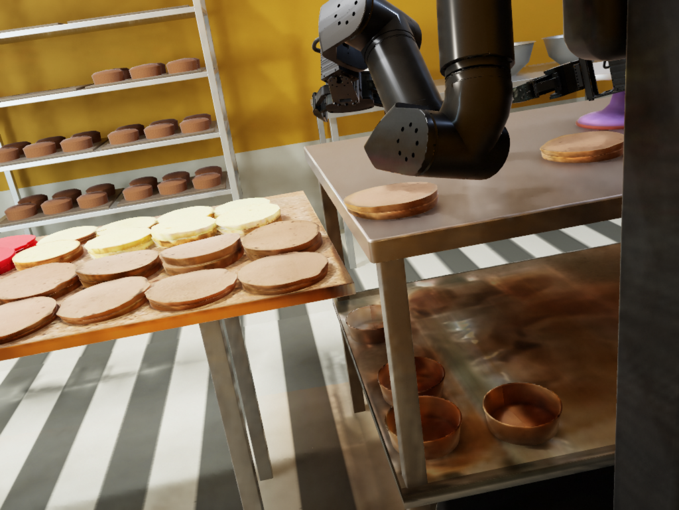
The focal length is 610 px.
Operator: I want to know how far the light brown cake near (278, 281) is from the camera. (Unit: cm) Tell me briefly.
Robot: It's about 102 cm away.
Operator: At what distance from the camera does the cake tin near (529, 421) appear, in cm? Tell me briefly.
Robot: The depth is 123 cm.
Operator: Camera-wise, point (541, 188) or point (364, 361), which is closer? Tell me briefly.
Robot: It's point (541, 188).
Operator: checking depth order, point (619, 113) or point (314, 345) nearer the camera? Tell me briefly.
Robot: Point (619, 113) is closer to the camera.
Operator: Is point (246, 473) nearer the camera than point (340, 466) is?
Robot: yes
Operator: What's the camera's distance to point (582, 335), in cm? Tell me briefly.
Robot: Close to 153 cm.
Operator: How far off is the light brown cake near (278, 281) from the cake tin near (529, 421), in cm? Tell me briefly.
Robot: That's roughly 61 cm.
